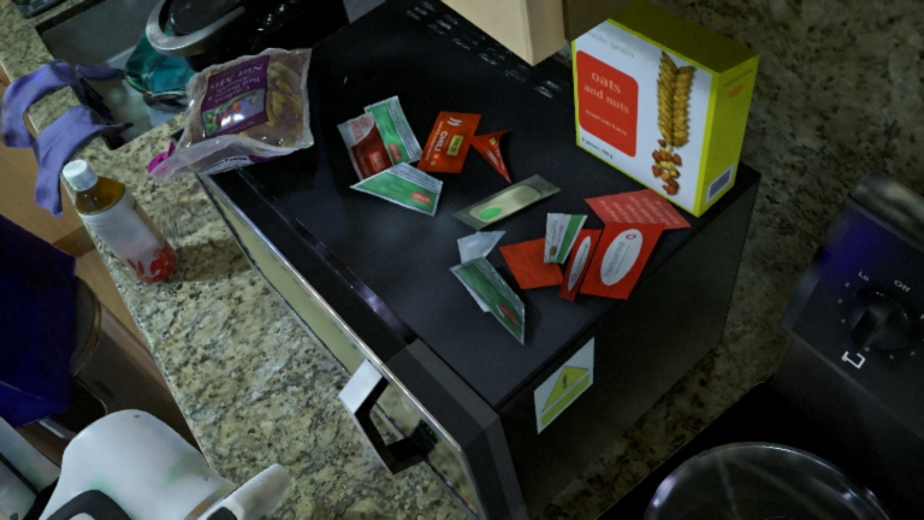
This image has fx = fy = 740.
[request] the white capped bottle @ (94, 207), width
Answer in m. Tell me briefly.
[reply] Probably around 0.066 m.
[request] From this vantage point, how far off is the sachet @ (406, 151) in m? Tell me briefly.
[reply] About 0.703 m from the camera.
